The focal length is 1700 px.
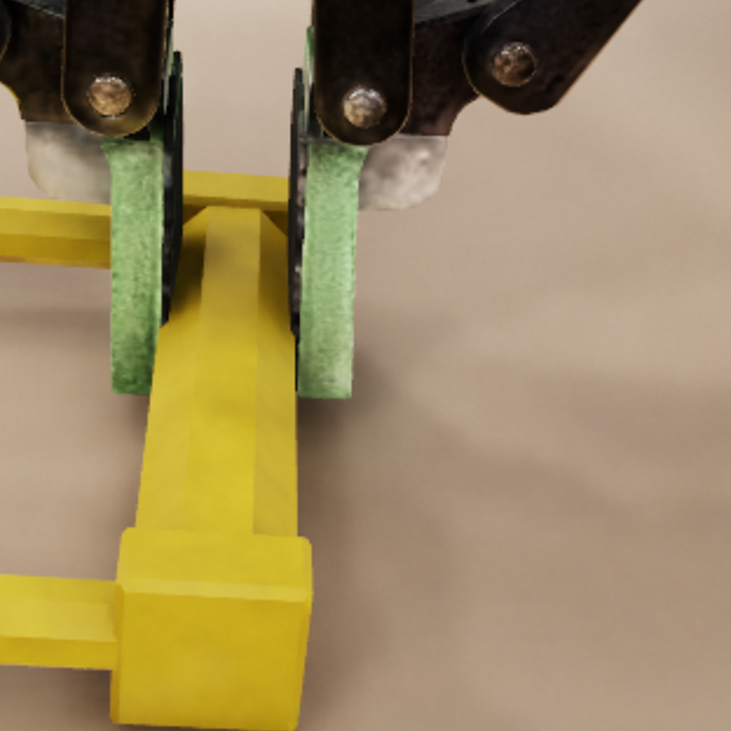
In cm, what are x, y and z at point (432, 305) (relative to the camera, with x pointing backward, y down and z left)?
(-26.3, -0.9, -1.0)

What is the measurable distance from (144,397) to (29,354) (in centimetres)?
1.9

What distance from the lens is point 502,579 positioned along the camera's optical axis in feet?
0.689

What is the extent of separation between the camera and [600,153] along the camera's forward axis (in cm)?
31.5

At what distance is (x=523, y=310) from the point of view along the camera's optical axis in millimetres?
264

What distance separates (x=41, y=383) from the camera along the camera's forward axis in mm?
237

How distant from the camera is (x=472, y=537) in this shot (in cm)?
21.6

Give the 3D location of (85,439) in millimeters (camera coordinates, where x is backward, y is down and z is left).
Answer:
(-227, 10, 37)

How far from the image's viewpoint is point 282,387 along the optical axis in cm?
21.2

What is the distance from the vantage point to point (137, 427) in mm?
230

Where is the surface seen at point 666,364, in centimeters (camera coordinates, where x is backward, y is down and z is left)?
(-25.4, 0.0, -4.5)

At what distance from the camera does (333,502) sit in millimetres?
220

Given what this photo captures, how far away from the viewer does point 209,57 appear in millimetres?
339
